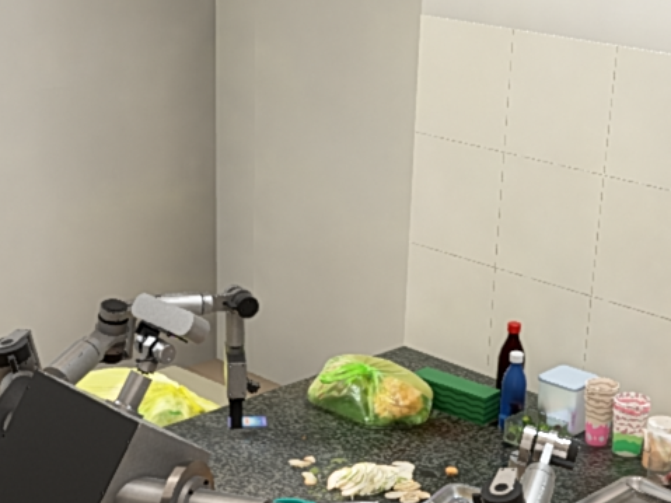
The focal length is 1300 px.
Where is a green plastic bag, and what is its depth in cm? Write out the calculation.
Position in the image: (357, 395)
Edges: (321, 373), (430, 410)
Span in pixels = sqrt((430 - 321)**2 + (410 - 373)**2) = 115 px
Actual span ~ 28.0 cm
Depth = focal length * actual span / span in pixels = 1300 * 28.0 / 115 = 316.5 cm
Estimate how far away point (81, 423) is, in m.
2.065
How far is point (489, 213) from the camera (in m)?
3.326
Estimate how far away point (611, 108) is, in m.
3.015
